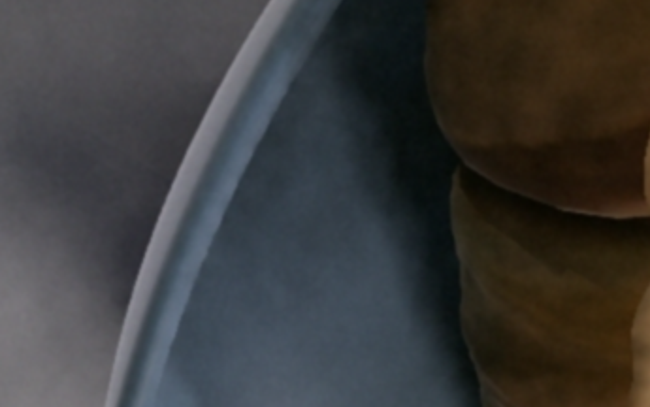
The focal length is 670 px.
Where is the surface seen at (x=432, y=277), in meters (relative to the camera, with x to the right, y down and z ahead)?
(0.014, 0.011, 0.101)

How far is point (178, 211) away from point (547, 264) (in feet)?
0.09

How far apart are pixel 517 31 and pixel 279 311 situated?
0.05m

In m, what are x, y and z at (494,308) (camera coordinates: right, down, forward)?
(0.015, 0.010, 0.065)

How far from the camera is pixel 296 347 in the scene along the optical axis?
0.304 ft

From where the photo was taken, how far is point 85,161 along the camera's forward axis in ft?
0.39

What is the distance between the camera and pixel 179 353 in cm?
8.0

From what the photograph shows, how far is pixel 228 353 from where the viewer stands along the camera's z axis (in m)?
0.09

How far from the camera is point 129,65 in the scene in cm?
11.9

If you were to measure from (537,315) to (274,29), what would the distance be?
0.03 meters

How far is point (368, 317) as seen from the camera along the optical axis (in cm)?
9.7

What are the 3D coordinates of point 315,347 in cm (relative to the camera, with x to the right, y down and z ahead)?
(-0.1, 2.0, 9.4)

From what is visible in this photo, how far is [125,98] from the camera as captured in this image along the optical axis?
0.12 m

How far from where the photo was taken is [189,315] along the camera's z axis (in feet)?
0.26

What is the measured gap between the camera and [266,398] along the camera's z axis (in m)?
0.09
